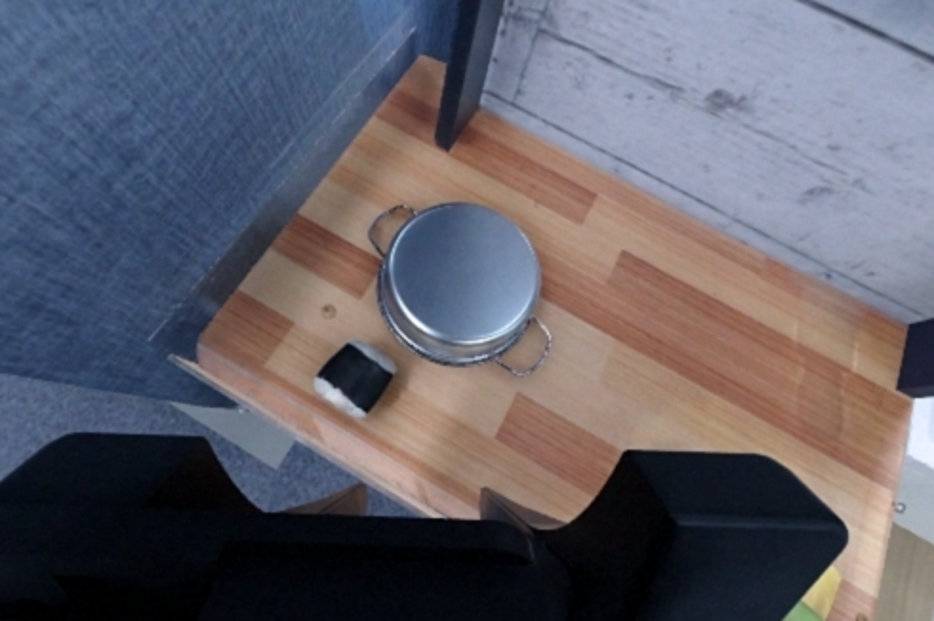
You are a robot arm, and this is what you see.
How far should the jaws open to grab the silver metal pot (mm)?

94 mm

Grasp planning: width of the sushi (mm)?

31 mm

Using depth, how far is the sushi located at [366, 366] from the silver metal pot located at [490, 282] (mm)?

80 mm

